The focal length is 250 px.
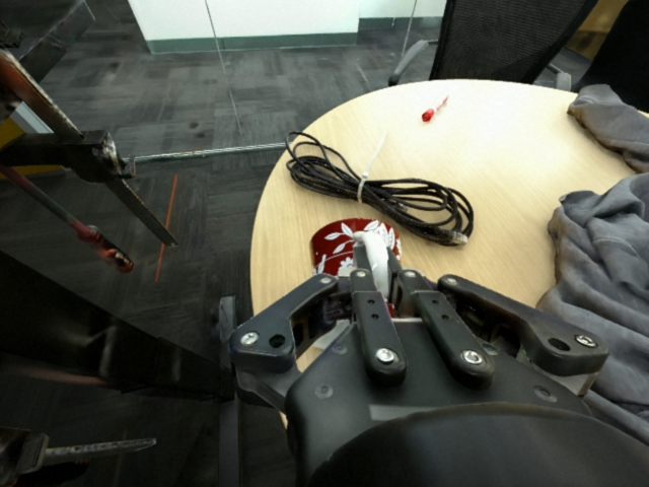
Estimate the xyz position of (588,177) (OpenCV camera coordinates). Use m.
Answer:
(0.438, -0.110, 0.411)

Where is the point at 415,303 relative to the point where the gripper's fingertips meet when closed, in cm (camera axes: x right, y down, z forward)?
(0.6, 1.4, -7.0)

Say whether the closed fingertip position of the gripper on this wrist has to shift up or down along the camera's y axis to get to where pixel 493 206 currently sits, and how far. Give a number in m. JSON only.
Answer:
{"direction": "up", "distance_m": 0.066}

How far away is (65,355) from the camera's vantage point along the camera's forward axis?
0.248 meters

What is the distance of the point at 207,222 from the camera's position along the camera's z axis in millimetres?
1281

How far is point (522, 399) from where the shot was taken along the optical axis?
2.66 inches

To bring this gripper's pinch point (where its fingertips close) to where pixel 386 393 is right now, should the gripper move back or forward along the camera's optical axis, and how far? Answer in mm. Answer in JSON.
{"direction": "back", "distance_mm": 103}

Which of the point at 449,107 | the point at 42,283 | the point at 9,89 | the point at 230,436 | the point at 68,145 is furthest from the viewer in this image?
the point at 230,436

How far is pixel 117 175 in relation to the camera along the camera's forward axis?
0.223m

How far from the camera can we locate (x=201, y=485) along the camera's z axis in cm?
73.1

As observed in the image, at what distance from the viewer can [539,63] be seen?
928 millimetres

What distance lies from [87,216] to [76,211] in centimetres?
8.1

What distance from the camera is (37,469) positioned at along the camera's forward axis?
0.378 ft

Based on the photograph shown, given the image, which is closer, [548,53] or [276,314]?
[276,314]

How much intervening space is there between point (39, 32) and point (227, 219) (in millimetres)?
1124

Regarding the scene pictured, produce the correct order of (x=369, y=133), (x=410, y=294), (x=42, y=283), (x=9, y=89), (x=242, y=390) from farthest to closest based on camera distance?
(x=369, y=133) > (x=42, y=283) > (x=9, y=89) > (x=410, y=294) > (x=242, y=390)

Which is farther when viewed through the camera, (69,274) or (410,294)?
(69,274)

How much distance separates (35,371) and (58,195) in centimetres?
166.3

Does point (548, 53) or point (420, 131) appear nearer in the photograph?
point (420, 131)

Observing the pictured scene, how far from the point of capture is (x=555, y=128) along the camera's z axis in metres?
0.494

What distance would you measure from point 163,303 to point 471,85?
1280mm

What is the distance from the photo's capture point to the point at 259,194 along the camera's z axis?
4.616 feet

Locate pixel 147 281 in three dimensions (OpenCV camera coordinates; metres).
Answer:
(-0.778, 0.167, 1.087)

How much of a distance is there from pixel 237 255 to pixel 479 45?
1.358 metres

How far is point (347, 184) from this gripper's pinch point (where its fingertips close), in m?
0.201

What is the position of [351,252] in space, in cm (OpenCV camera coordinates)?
(2.2, 0.7, 20.1)

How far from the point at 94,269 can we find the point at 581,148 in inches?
65.69
